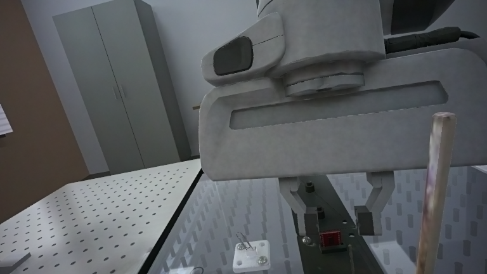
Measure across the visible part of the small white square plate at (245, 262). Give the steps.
Physical size ≈ 4.1 cm
Edge pixels: (233, 258), (270, 254)
Apparent size = √((270 − 233)² + (258 − 254)²) = 37 px
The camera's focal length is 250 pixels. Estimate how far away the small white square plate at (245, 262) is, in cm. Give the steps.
Distance = focal length × physical size / apparent size = 250 × 4.1 / 37 = 27.7 cm
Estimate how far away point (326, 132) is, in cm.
17.2
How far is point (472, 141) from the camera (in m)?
0.148
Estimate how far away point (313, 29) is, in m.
0.150
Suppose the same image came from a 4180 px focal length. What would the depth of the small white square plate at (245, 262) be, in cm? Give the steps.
Distance = focal length × physical size / apparent size = 4180 × 4.1 / 37 = 463.2 cm
